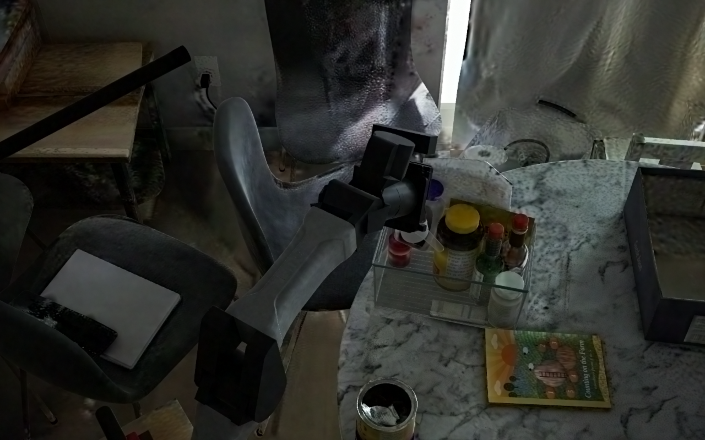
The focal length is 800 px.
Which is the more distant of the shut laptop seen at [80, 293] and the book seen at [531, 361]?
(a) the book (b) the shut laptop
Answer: b
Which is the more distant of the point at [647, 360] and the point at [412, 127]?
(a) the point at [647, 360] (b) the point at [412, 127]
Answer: b
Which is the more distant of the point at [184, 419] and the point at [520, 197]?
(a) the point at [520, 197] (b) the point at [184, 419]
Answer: a
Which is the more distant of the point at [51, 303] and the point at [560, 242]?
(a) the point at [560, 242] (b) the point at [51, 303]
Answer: b
